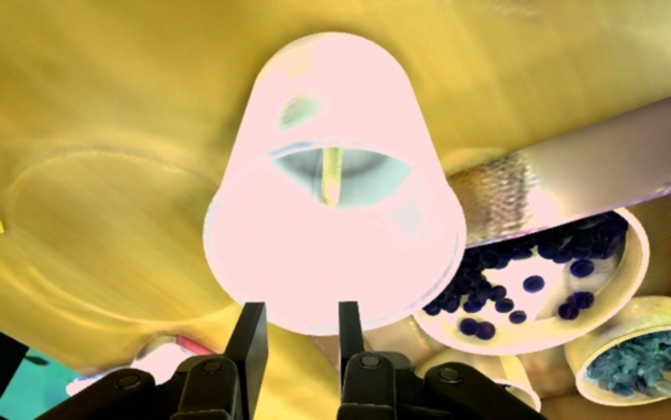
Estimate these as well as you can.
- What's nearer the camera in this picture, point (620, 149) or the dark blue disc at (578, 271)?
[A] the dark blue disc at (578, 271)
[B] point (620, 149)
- B
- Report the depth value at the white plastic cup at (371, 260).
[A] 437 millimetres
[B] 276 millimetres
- B
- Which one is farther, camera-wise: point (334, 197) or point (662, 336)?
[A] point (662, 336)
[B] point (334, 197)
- A
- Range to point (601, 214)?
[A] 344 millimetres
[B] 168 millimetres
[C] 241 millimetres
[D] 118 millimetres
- A
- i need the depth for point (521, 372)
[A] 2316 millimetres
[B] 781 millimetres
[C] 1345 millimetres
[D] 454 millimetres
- D
